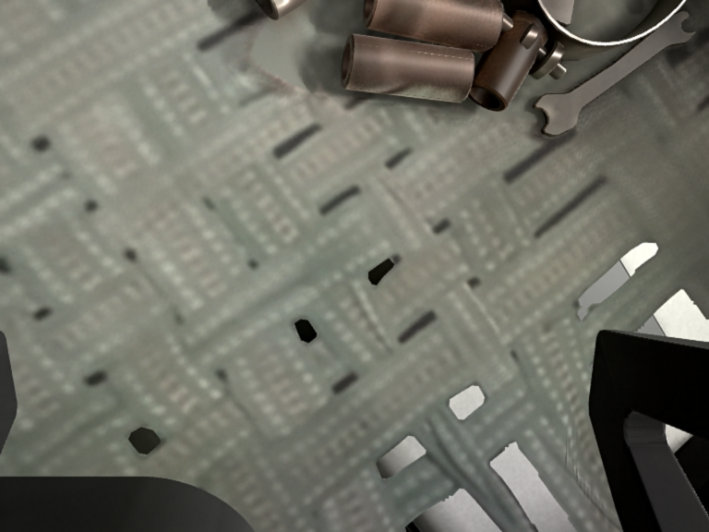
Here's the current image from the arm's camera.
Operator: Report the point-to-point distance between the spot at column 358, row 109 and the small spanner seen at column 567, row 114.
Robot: 11.8cm
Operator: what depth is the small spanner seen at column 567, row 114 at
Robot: 42.3cm
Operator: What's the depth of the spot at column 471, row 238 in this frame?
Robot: 41.1cm
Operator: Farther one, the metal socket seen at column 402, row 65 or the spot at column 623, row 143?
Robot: the spot at column 623, row 143
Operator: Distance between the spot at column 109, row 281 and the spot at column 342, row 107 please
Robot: 14.6cm
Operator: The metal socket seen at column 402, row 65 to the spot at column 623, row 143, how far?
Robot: 14.4cm
